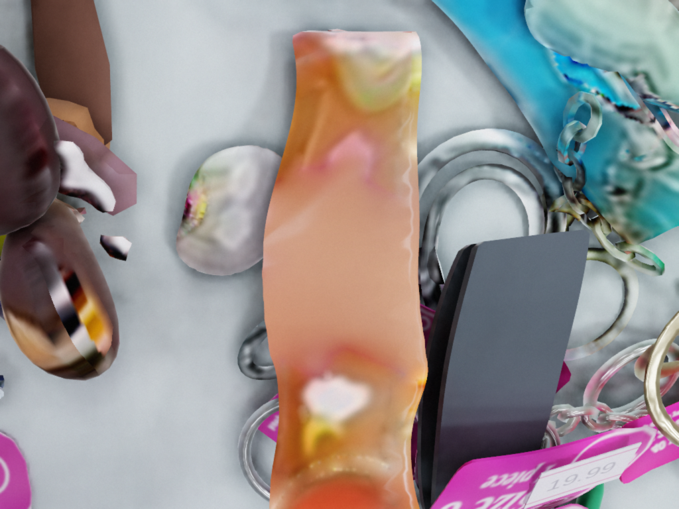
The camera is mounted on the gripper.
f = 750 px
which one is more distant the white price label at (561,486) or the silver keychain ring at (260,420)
The silver keychain ring
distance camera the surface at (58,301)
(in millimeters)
~113 millimeters
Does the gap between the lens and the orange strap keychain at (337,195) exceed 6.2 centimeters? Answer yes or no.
Yes
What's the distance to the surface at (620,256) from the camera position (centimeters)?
~14.2 centimeters
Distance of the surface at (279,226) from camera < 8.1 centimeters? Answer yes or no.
No
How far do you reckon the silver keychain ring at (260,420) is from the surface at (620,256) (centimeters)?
~7.9 centimeters
